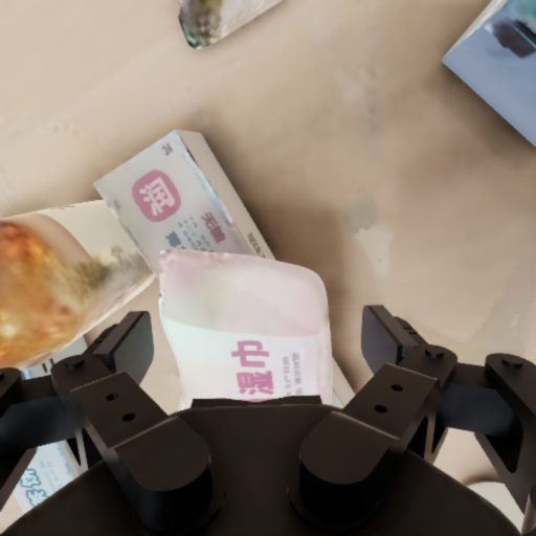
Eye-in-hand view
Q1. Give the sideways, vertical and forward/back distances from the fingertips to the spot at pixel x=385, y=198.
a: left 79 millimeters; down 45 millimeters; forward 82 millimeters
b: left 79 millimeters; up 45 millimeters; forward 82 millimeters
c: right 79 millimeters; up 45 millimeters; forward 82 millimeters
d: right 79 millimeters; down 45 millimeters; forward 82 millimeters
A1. c

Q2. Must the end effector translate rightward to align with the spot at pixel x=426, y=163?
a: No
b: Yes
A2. b

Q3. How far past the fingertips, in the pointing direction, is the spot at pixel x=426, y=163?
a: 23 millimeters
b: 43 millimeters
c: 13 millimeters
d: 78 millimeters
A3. d

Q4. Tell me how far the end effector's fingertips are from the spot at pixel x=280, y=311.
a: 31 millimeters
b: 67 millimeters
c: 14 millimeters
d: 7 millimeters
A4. a

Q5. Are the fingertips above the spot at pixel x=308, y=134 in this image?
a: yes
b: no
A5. b

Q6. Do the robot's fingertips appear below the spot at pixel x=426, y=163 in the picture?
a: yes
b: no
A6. a

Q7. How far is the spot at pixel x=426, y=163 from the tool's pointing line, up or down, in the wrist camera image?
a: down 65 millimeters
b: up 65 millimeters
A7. b

